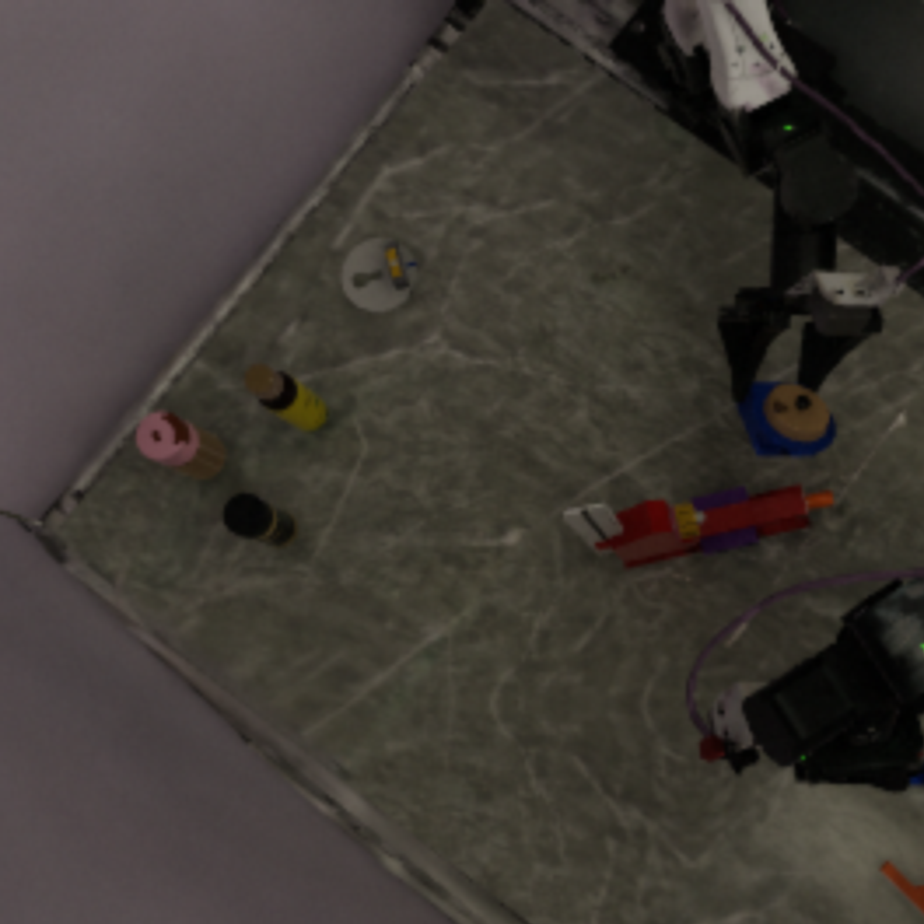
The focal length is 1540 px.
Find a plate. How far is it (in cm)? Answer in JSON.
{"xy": [369, 299], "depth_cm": 154.3}
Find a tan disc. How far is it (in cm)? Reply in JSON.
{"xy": [803, 421], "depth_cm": 133.7}
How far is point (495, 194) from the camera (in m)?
1.56
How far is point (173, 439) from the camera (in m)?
1.42
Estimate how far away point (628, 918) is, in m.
1.44
